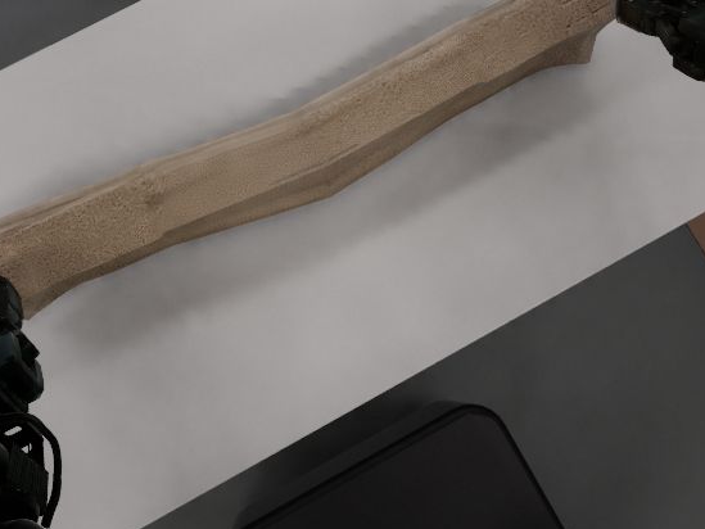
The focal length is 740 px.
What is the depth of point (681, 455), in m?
1.663
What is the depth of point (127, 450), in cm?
89.2
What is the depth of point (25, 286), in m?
0.809
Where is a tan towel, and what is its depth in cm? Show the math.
Location: (357, 126)
Edge pixels: (282, 114), (319, 200)
Size in pixels = sqrt((319 - 282)**2 + (200 - 114)**2) = 94 px
True size ~ 11.1 cm
Distance = focal length * true size / size in pixels = 740 * 11.1 / 94 = 87.4 cm
